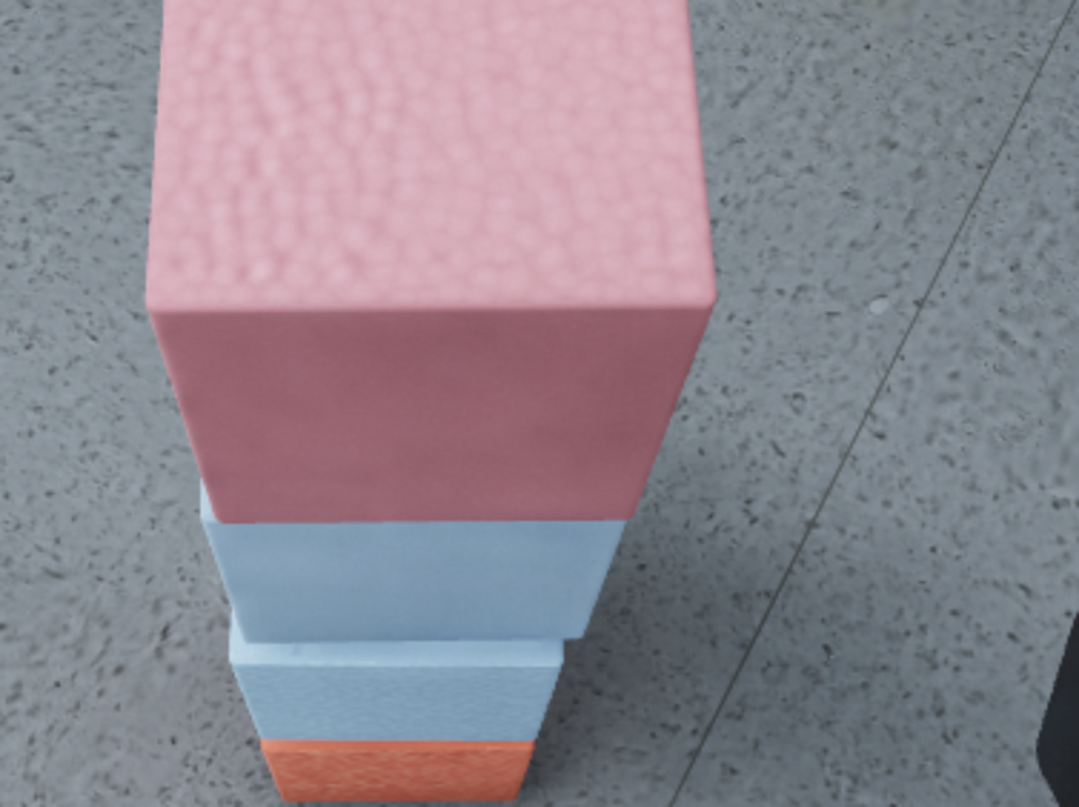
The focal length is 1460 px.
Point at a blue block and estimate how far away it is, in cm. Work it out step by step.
Pixel: (490, 671)
Edges: (235, 675), (548, 700)
Span in pixels = sqrt((548 - 235)^2 + (700 - 675)^2) = 314 px
Actual span: about 5.6 cm
Distance from the camera = focal length * actual span / span in pixels = 1460 * 5.6 / 314 = 26.0 cm
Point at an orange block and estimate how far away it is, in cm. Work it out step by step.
Pixel: (462, 768)
Edges: (269, 769), (526, 772)
Span in pixels = sqrt((526 - 269)^2 + (772 - 769)^2) = 257 px
Actual span: about 5.4 cm
Distance from the camera = focal length * actual span / span in pixels = 1460 * 5.4 / 257 = 30.7 cm
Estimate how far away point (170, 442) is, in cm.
37.3
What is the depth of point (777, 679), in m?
0.350
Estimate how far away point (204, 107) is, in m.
0.146
